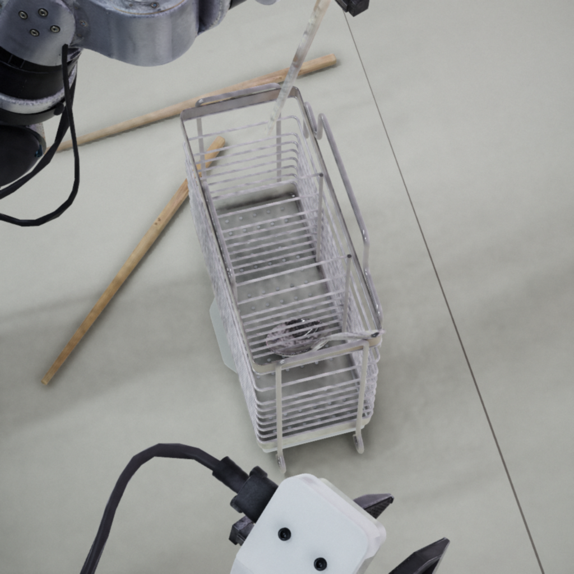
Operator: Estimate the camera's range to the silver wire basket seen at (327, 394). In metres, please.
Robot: Somewhere near 1.044 metres.
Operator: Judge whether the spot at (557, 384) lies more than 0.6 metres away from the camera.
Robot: yes
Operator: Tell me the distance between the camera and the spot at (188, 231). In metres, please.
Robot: That's 1.207 metres.
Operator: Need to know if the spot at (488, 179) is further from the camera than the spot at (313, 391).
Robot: yes
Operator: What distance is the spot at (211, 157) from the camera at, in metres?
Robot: 1.231 metres, roughly.
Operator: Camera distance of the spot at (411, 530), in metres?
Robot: The spot at (411, 530) sits about 1.089 metres away.
